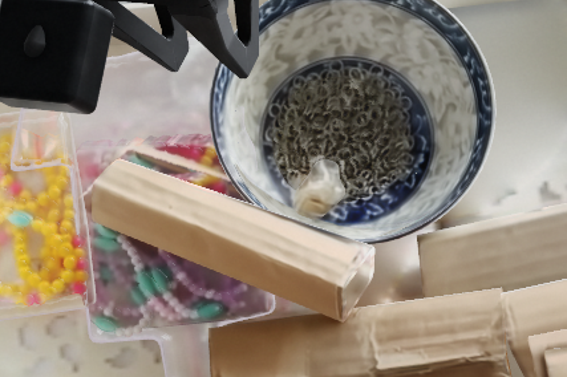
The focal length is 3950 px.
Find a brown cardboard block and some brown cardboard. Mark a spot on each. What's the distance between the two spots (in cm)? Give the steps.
Brown cardboard block: at (323, 256), depth ≈ 160.2 cm
Brown cardboard: at (547, 340), depth ≈ 156.2 cm
Gap in the image plane ≈ 9.2 cm
Depth gap = 160.2 − 156.2 = 4.0 cm
Straight-line distance = √(gap in the image plane² + depth gap²) = √(9.2² + 4.0²) = 10.0 cm
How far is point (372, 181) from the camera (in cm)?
167.2
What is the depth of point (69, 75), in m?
1.512
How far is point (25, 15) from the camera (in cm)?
152.9
